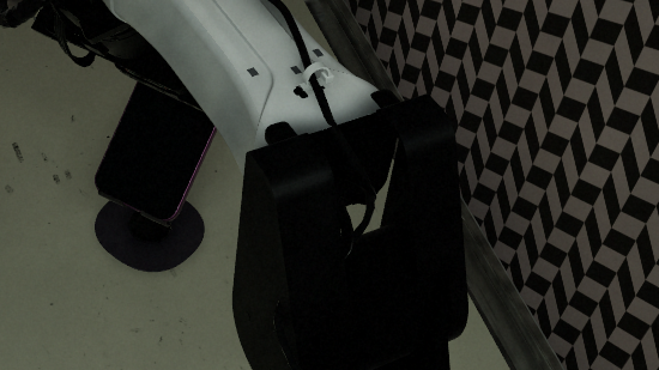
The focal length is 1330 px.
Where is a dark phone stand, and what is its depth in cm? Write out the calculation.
Pixel: (169, 244)
Endpoints: (94, 228), (202, 240)
Apparent size = √((202 - 94)² + (240 - 228)²) = 109 px
Real size ≈ 8.6 cm
Depth = focal length · real size / apparent size = 1330 · 8.6 / 109 = 104.9 cm
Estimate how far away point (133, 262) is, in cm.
104.6
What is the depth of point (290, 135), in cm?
55.1
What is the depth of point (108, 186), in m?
1.007
